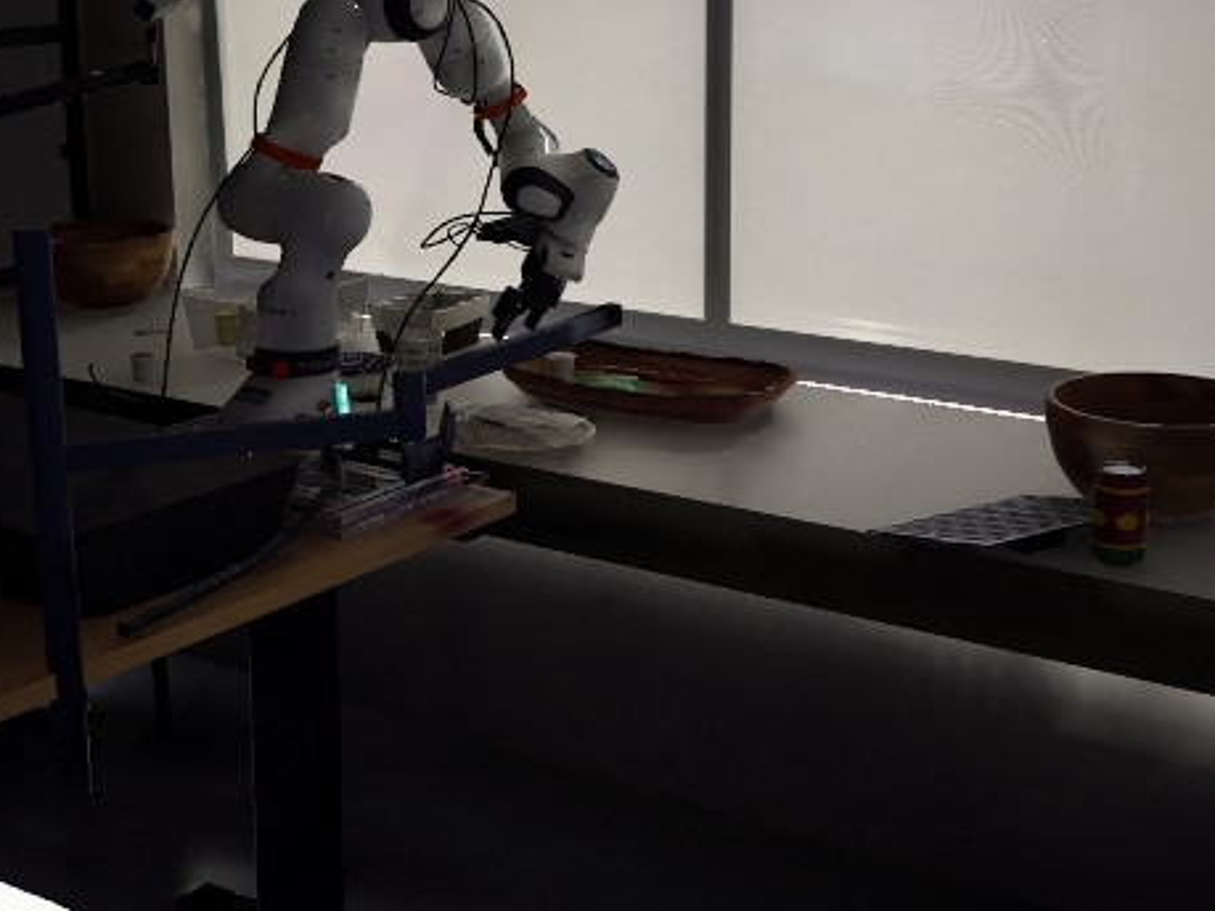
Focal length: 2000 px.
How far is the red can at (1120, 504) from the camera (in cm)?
249.1
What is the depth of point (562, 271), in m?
3.099
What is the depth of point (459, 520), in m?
2.695
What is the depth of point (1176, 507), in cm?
261.4
